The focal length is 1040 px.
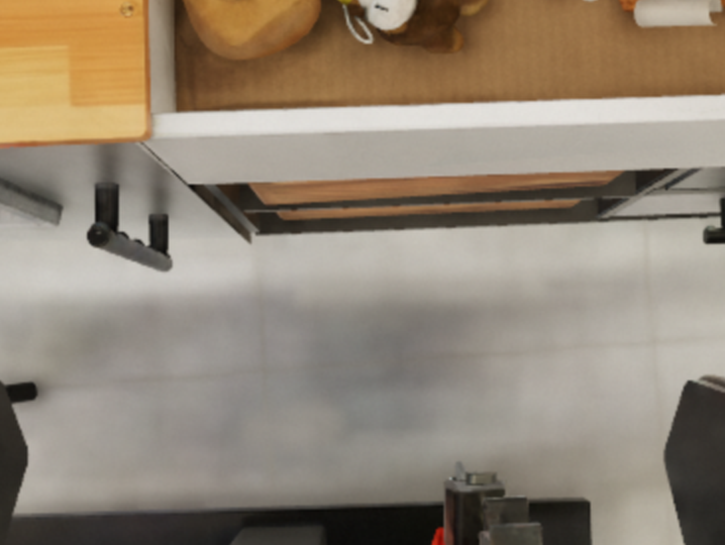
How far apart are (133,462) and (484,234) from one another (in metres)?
0.428

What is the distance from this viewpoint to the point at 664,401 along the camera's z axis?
3.462 feet

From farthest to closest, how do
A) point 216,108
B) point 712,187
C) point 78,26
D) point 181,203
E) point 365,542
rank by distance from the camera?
point 365,542
point 712,187
point 181,203
point 216,108
point 78,26

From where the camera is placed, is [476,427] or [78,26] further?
[476,427]

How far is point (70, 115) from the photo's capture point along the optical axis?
50.1cm

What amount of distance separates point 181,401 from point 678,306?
519 mm

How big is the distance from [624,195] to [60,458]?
616 millimetres

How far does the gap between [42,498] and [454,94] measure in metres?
0.685

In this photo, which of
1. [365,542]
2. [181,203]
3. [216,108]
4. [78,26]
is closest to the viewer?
[78,26]

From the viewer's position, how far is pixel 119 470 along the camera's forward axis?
3.468 feet

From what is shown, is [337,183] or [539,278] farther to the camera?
[539,278]

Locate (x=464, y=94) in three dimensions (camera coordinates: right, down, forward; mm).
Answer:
(58, -101, 590)

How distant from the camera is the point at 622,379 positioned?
3.470 feet

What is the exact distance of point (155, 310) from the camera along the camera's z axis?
1.069m

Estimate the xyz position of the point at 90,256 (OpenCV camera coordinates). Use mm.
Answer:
(-280, -16, 1075)

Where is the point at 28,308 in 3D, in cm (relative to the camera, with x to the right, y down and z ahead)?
(-34.2, 3.7, 107.1)

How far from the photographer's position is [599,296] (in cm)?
106.5

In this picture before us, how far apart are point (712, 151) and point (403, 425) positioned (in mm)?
532

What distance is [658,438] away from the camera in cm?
105.2

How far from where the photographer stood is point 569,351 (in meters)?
1.060

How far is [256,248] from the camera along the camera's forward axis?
107.3 centimetres

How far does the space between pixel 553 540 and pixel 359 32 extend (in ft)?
1.990

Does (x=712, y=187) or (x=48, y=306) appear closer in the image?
(x=712, y=187)
